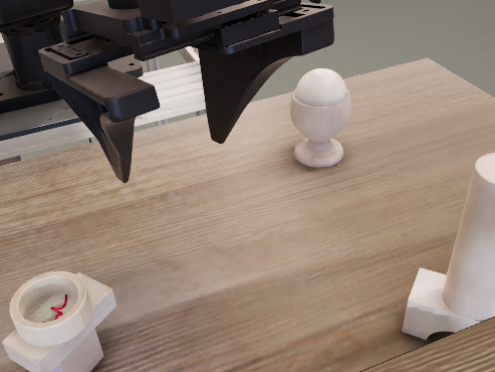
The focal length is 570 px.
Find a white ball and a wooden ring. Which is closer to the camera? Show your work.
White ball: at (318, 89), depth ≈ 44.9 cm
Wooden ring: at (71, 286), depth ≈ 32.7 cm
Compare the depths: 32.7 < 44.9
Answer: wooden ring
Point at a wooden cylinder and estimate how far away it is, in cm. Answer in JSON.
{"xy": [490, 271], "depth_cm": 29.3}
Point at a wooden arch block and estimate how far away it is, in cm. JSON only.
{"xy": [420, 313], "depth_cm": 33.3}
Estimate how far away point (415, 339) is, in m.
0.345
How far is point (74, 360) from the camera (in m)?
0.328
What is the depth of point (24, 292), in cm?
32.0
